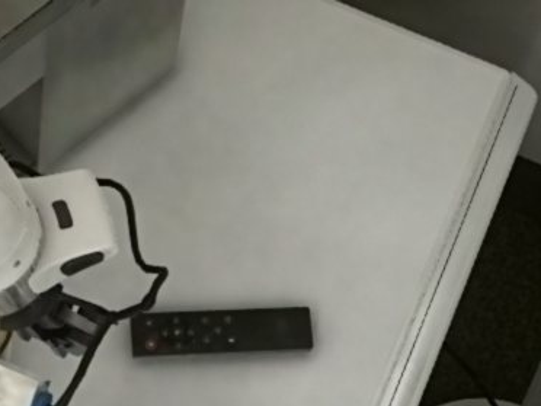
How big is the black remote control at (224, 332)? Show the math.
Real size ~ 15.1 cm
Opposite edges: (131, 336), (311, 329)
Size in the image = sqrt((311 - 131)**2 + (336 - 329)**2) = 180 px
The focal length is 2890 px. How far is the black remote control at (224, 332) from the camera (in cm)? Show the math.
Depth = focal length * real size / size in the image = 2890 * 15.1 / 180 = 242.4 cm
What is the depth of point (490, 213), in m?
2.543
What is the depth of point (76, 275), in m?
2.429
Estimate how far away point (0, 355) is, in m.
2.292
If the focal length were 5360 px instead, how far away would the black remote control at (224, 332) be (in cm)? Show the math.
Depth = focal length * real size / size in the image = 5360 * 15.1 / 180 = 449.6 cm
